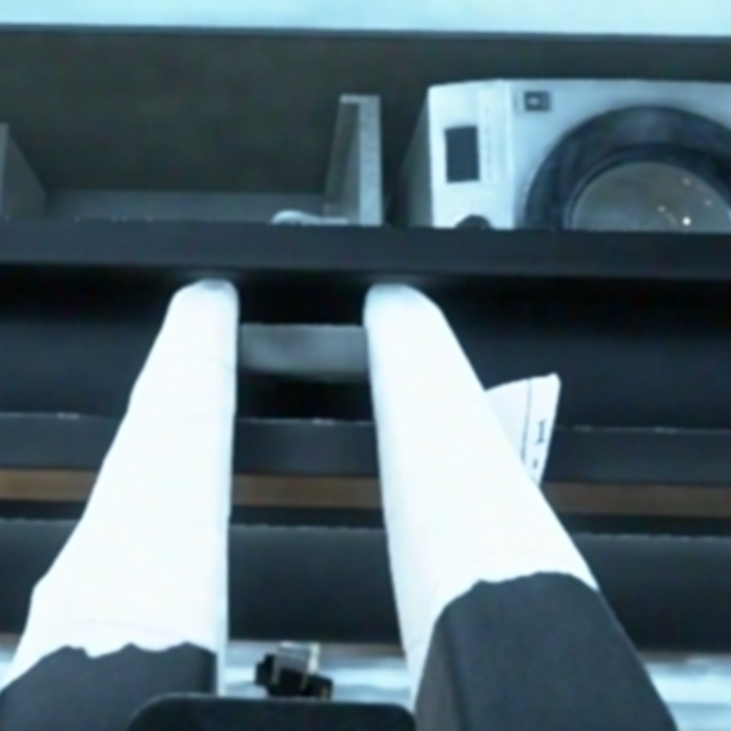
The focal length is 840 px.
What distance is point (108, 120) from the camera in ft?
5.95

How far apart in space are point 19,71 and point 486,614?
5.898 ft

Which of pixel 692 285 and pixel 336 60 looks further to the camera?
pixel 336 60

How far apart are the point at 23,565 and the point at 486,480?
0.26m

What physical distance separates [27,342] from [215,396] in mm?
45

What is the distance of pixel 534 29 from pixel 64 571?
1689mm

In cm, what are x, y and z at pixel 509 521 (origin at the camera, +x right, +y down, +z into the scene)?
(1.4, 1.5, 8.6)

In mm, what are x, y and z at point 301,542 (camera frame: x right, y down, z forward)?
(-25, 67, 317)

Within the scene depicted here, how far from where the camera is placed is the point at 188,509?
3.25 inches

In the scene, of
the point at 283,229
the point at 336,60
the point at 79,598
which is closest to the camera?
the point at 79,598

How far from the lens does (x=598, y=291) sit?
13.2cm

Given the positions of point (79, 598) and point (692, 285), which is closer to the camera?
point (79, 598)

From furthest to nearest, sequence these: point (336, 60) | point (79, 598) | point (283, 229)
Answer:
point (336, 60) > point (283, 229) > point (79, 598)

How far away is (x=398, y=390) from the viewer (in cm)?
10.4

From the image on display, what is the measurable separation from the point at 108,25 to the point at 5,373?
1.58m

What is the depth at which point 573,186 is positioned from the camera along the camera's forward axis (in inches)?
58.01

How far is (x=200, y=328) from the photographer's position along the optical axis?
11.2 centimetres

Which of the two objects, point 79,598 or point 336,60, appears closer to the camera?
point 79,598

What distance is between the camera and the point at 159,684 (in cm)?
6.5

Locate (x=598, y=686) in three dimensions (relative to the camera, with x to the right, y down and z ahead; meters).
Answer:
(0.018, 0.026, 0.070)

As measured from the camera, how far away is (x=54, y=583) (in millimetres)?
73

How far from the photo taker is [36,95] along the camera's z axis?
1700 mm

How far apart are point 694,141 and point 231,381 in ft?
5.17
